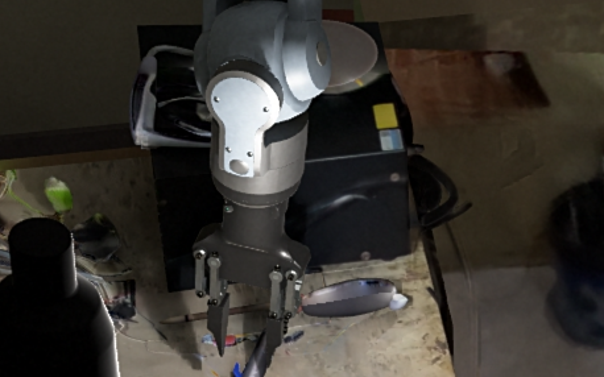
Operator: From where this photo was taken, how far away is the long grey rod at pixel x=257, y=357? [metres]
Robot: Around 2.56 m.
Operator: What's the camera depth reading for point x=371, y=143? [metres]
Robot: Around 2.64 m.
Operator: Range to point x=391, y=299? [metres]
Robot: Around 2.64 m.
Operator: Guess how far point x=404, y=309 is from the lens. [metres]
Robot: Around 2.65 m.
